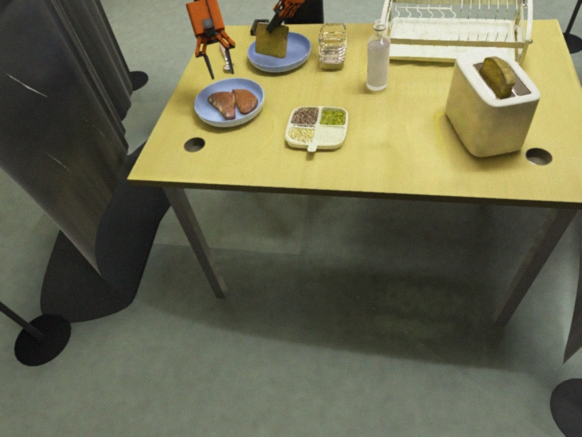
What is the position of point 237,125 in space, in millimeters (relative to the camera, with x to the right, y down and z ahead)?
(-154, -270, 1288)

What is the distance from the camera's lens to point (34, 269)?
1.98m

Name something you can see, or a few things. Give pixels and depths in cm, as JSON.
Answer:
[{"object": "white dish rack", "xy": [468, 44], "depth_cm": 128.7}, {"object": "bottle", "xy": [380, 77], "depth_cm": 127.8}, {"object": "white toaster", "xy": [477, 124], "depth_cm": 104.8}, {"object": "metal wire basket", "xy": [333, 60], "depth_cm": 143.7}, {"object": "brown steak", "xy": [223, 101], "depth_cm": 132.5}, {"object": "brown toast slice", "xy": [264, 38], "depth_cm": 140.6}]

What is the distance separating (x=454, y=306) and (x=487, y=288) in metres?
0.15

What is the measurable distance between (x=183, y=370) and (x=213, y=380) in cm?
12.6

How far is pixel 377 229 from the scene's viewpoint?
6.289 ft

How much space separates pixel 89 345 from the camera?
5.634ft

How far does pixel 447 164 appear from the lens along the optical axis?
3.627ft

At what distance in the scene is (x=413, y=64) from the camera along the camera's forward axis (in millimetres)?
1384

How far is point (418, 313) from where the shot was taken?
1.66 meters

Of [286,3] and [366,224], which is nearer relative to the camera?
[286,3]

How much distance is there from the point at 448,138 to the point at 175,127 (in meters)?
0.77

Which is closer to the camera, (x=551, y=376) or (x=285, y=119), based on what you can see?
(x=285, y=119)

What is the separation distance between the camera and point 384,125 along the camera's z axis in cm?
122.1

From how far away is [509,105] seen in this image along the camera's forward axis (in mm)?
978

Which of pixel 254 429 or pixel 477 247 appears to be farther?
pixel 477 247

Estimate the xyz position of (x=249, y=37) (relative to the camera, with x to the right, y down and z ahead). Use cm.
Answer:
(-15.0, -64.8, 158.9)

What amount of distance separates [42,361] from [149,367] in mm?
426
